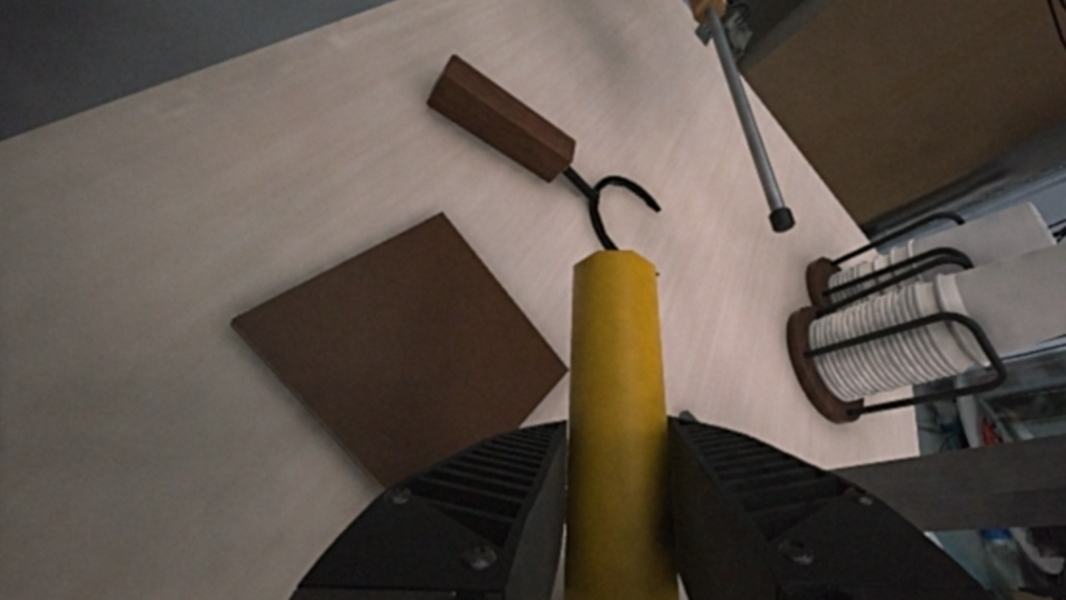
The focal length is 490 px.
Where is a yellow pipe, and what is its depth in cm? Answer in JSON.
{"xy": [617, 523], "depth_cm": 9.4}
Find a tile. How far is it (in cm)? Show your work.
Position in the image: (398, 373)
Opposite edges: (316, 421), (495, 277)
Apparent span = sqrt((495 - 316)**2 + (421 - 277)**2) = 230 px
Actual span ~ 9.9 cm
Distance from the camera = focal length * actual span / apparent span = 490 * 9.9 / 230 = 21.1 cm
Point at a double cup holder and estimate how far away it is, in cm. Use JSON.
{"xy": [797, 338], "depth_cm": 41.5}
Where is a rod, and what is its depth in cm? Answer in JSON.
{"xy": [704, 5], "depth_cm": 31.5}
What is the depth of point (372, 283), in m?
0.201
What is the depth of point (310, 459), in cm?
17.0
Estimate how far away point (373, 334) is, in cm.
19.4
